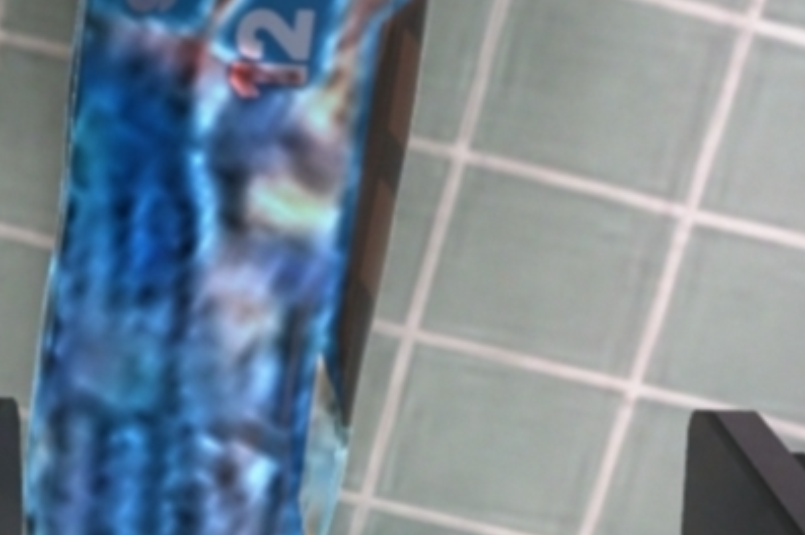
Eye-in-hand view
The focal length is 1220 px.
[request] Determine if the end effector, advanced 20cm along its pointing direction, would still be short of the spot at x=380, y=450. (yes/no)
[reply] No.
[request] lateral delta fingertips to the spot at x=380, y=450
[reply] The left/right gap between the gripper fingers and the spot at x=380, y=450 measures 0.6cm right.
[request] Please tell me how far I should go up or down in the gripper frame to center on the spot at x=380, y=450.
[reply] For the arm to point straight at the spot at x=380, y=450, its up/down shift in the gripper's own frame is 4.2cm down.
